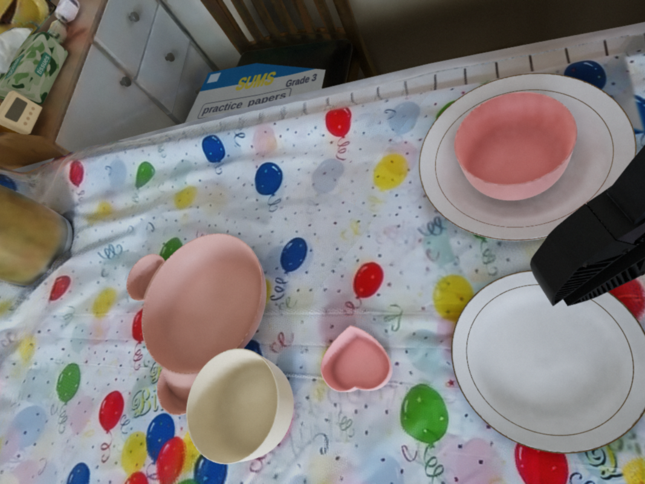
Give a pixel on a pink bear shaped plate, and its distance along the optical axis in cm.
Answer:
(190, 291), 58.1 cm

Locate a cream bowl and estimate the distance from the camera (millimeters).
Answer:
(240, 408), 484 millimeters

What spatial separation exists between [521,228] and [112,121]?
92.6cm

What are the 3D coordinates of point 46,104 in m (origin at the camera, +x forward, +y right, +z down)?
(0.912, -0.574, -0.285)

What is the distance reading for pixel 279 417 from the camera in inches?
16.32

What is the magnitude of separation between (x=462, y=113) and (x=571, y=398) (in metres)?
0.311

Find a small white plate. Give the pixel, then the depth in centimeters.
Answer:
(549,386), 38.0 centimeters

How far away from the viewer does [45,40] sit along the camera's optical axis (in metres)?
0.919

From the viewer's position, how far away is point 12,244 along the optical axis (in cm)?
64.6

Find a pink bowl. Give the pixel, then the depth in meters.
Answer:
(490, 155), 0.486 meters

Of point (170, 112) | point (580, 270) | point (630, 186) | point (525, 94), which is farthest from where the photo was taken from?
point (170, 112)

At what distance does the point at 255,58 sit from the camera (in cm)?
123.9

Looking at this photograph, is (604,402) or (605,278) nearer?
(605,278)

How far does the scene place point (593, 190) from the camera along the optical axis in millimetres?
415

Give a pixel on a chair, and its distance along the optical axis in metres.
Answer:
(324, 46), 1.145 metres

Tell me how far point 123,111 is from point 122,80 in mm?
69

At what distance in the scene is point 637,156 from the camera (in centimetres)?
22.1

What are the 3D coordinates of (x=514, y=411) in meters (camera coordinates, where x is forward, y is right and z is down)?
(0.378, 0.164, 0.144)

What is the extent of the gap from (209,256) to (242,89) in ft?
2.496

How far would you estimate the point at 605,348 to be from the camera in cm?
37.4

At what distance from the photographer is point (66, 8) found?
101.0cm

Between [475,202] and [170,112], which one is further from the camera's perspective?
[170,112]

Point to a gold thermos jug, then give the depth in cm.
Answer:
[3,238], 63.4 cm
